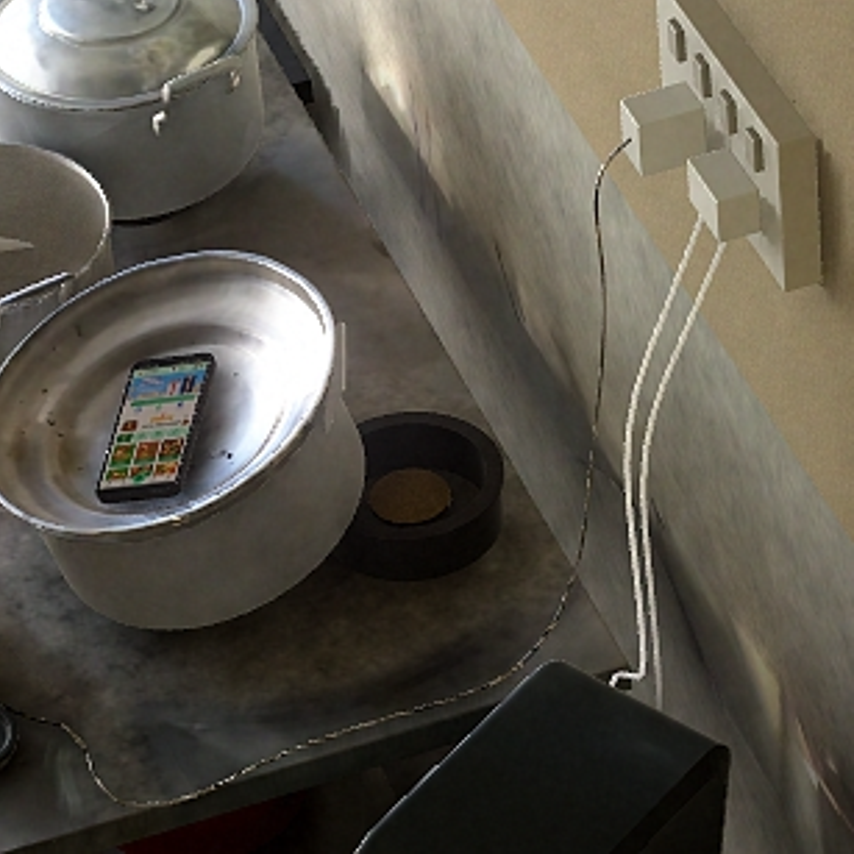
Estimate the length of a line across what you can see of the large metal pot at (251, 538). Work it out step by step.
Actual size ~ 28.0 cm
Edges: (86, 604), (356, 428)
Size in the image = sqrt((356 - 86)**2 + (604 - 428)**2) = 322 px
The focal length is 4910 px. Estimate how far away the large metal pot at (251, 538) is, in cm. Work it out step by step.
Distance = focal length * actual size / size in the image = 4910 * 28.0 / 322 = 427.0 cm
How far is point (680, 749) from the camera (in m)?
3.802
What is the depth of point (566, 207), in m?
4.344
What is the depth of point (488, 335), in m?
4.776
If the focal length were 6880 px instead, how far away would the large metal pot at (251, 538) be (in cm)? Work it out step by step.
Distance = focal length * actual size / size in the image = 6880 * 28.0 / 322 = 598.3 cm
